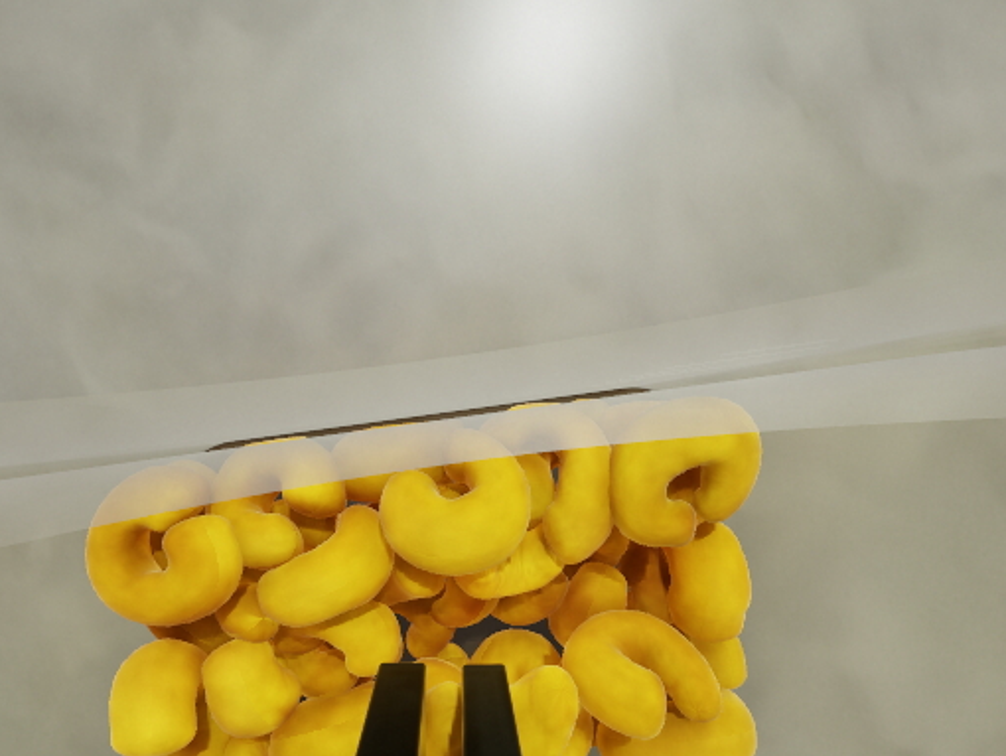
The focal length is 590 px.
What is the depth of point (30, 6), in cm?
15.5
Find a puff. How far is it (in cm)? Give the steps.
Location: (620, 678)
Endpoints: (609, 610), (663, 724)
Apparent size = sqrt((663 - 609)**2 + (724 - 610)**2) = 126 px
Real size ~ 2.6 cm
Depth = focal length * real size / apparent size = 590 * 2.6 / 126 = 12.2 cm
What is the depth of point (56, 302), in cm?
16.2
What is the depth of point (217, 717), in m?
0.127
